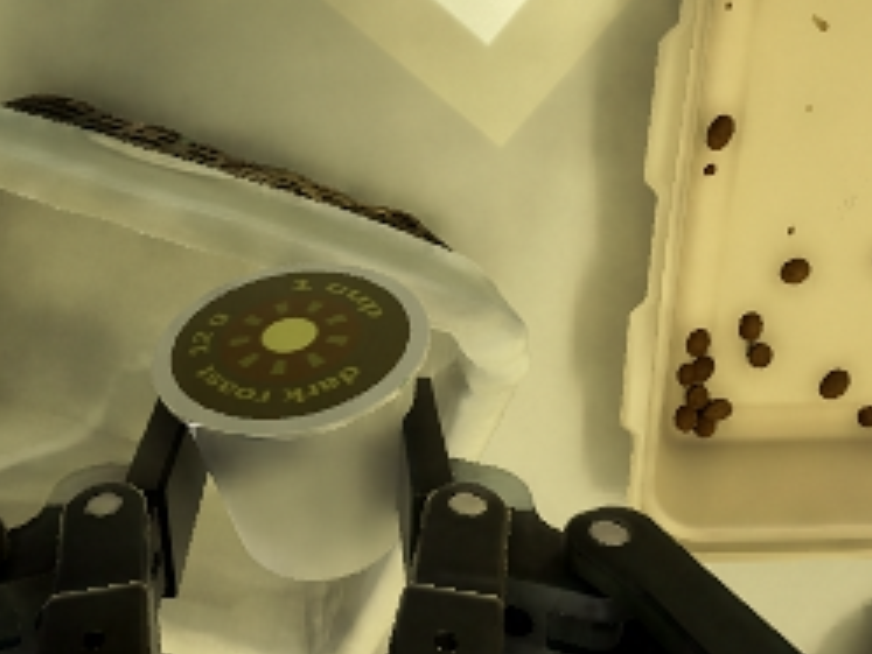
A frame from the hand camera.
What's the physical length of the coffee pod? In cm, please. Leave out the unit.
5.9
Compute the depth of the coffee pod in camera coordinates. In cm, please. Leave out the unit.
14.2
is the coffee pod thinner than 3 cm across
No.
